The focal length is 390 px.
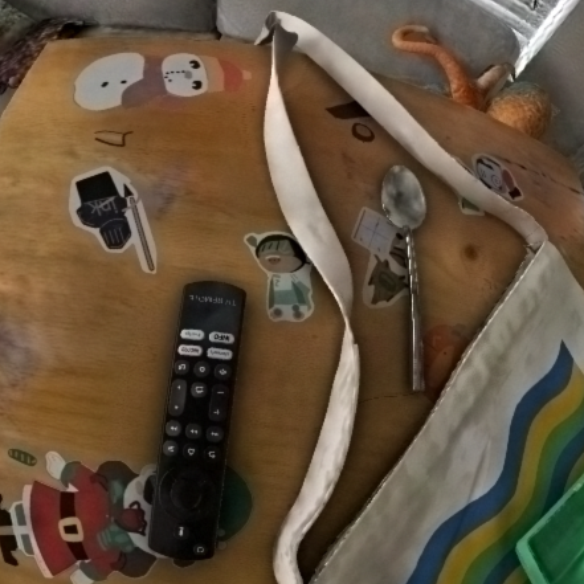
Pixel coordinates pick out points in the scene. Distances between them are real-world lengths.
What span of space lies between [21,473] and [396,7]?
4.042 ft

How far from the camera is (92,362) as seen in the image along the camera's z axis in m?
0.197

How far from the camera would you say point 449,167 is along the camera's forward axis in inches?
10.90

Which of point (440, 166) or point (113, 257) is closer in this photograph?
point (113, 257)

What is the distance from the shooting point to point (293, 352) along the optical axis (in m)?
0.225

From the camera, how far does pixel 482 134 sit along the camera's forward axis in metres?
0.340

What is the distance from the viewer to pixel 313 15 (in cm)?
92.6

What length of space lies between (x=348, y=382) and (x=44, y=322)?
0.604 feet

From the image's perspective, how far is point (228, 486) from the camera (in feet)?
0.630

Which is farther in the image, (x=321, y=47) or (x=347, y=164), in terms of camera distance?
(x=321, y=47)

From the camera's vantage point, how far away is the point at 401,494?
0.652 ft

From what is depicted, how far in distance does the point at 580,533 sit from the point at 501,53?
3.941 feet

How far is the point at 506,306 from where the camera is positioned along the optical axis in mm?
256

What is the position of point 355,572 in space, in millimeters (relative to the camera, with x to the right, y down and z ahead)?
(42, 155, 175)

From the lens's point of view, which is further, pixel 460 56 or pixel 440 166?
pixel 460 56

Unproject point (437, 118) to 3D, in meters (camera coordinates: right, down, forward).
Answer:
(0.142, -0.167, 0.330)

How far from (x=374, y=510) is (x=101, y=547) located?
0.159 metres

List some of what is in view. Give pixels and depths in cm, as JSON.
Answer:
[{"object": "black remote control", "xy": [184, 523], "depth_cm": 16.6}, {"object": "orange octopus", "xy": [522, 99], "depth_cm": 81.4}, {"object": "striped tote bag", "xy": [506, 454], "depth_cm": 23.1}, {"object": "spoon", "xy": [396, 194], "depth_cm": 28.0}]
